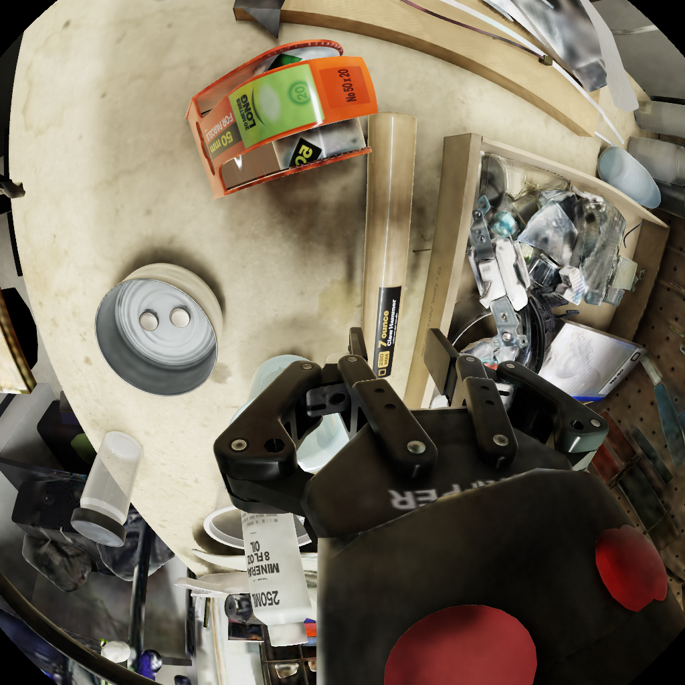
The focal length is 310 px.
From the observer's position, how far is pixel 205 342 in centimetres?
20.7

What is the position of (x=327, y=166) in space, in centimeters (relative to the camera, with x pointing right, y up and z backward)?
(-0.9, 10.5, -16.2)

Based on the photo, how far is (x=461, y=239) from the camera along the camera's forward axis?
160mm

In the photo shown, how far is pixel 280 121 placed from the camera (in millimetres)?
89

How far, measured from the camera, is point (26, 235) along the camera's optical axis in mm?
128

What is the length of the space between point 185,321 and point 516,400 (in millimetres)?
204

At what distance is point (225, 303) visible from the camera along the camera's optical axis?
0.196 metres

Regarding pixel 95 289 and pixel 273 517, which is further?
pixel 273 517

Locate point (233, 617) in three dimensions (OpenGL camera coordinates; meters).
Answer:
(-0.264, -0.663, -0.497)

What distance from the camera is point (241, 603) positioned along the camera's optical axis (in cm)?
52.6

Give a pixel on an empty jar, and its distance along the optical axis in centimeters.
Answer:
[114, 471], 19.9 centimeters

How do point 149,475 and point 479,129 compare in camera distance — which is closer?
point 479,129

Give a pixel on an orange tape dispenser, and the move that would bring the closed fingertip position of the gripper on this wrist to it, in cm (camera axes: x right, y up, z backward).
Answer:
(326, 96), offset (-3.4, 8.7, 8.9)

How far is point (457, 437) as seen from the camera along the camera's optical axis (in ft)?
0.283

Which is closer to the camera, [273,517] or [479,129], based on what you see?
[479,129]

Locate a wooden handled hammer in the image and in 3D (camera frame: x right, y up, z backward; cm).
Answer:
(386, 283), at (2.7, 3.7, -18.9)

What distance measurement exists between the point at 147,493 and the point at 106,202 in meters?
0.327

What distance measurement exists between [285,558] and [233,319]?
0.674 ft

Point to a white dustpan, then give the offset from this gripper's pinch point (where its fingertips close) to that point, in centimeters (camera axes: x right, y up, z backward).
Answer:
(240, 582), offset (-22.5, -46.1, -26.8)

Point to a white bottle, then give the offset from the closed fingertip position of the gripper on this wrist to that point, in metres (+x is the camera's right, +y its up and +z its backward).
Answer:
[289, 600], offset (-0.072, -0.210, -0.012)

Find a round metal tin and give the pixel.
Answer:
[147,361]

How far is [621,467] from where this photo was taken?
0.261m
